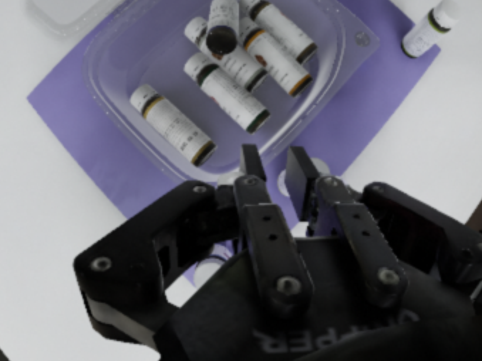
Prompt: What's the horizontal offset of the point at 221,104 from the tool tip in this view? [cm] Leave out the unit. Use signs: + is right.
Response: -2

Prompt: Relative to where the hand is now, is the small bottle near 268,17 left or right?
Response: right

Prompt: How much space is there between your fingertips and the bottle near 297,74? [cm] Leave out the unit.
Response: 12

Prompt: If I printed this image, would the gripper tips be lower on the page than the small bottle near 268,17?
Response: yes

